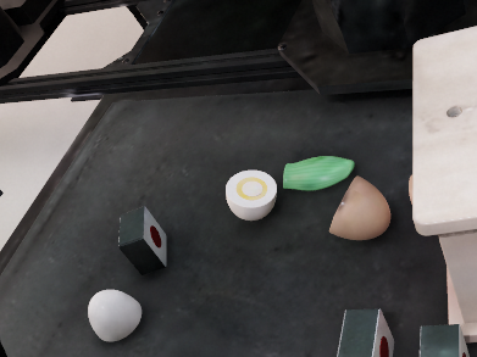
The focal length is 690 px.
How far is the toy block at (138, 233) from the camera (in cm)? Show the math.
True size: about 5.0 cm
Opposite edges: (130, 211), (153, 271)
Size in the image = sqrt((153 - 130)^2 + (271 - 211)^2) = 64 px
Depth = focal length * true size / size in the image = 690 * 5.0 / 64 = 53.9 cm
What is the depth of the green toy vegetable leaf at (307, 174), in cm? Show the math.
True size: about 5.6 cm
Opposite edges: (283, 179), (353, 167)
Size in the image = sqrt((353 - 283)^2 + (179 - 167)^2) = 71 px
Depth = focal length * true size / size in the image = 690 * 5.6 / 71 = 54.4 cm
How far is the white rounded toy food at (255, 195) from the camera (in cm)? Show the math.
True size: about 3.8 cm
Opposite edges: (225, 195), (276, 195)
Size in the image = 276 - 225 = 51 px
Depth = focal length * true size / size in the image = 690 * 3.8 / 51 = 51.4 cm
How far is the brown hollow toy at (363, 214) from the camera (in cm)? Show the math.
True size: about 3.8 cm
Opposite edges: (351, 239), (377, 189)
Size in the image = sqrt((377 - 351)^2 + (239 - 189)^2) = 56 px
Depth = focal length * true size / size in the image = 690 * 3.8 / 56 = 46.8 cm
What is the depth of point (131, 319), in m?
0.50
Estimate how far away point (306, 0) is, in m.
0.65
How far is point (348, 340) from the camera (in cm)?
39.1
